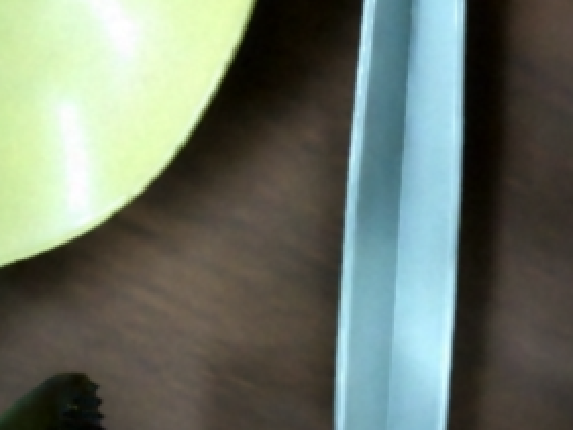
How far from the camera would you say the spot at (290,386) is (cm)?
11.1
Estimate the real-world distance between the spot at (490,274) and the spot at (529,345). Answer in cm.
0.9
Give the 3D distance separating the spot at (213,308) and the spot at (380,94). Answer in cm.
3.0
